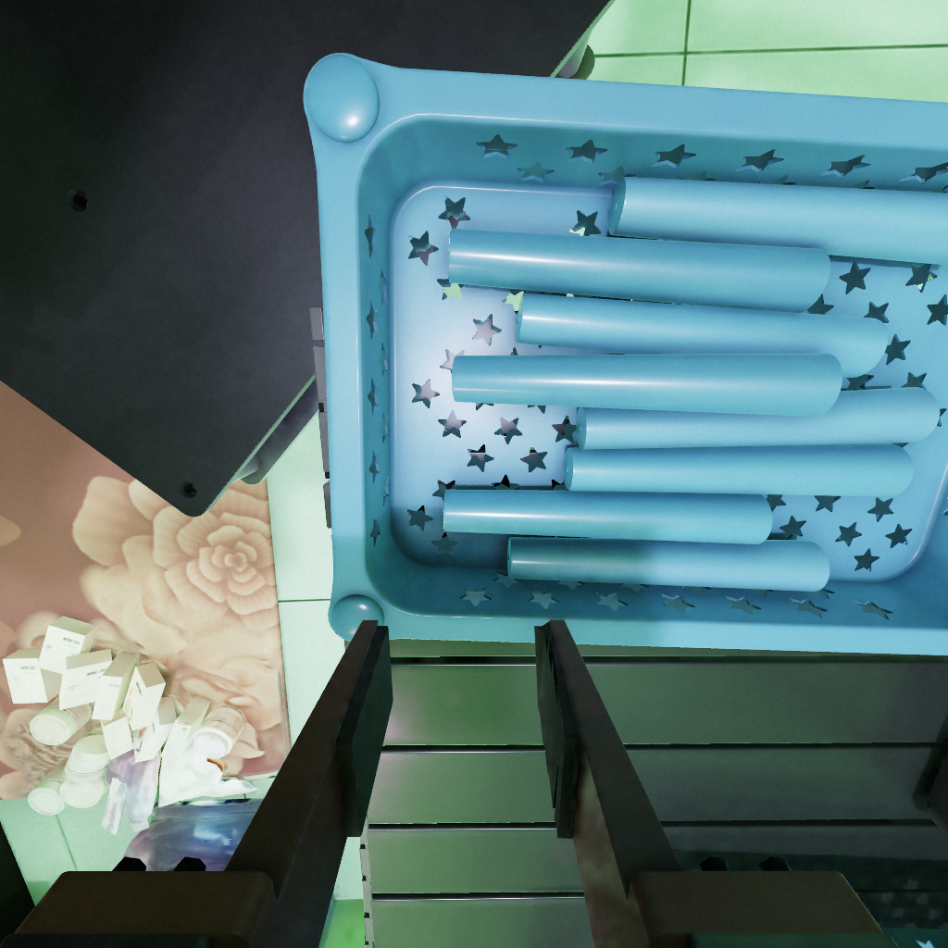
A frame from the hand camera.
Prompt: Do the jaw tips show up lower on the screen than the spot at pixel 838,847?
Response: No.

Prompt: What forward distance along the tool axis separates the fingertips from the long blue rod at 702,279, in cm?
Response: About 6.1 centimetres along the axis.

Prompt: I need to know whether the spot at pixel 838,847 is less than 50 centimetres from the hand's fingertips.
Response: yes

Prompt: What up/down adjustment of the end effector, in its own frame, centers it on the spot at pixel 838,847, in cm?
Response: It's 22.2 centimetres down in the gripper's frame.

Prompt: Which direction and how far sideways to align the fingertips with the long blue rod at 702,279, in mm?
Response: Maybe 82 millimetres to the right.

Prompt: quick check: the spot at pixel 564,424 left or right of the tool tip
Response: Easy: right.

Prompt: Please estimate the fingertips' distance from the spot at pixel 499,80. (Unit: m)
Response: approx 0.163 metres

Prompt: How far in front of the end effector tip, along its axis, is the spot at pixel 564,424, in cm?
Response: 10.0 centimetres.

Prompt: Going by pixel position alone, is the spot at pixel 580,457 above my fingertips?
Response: Yes.

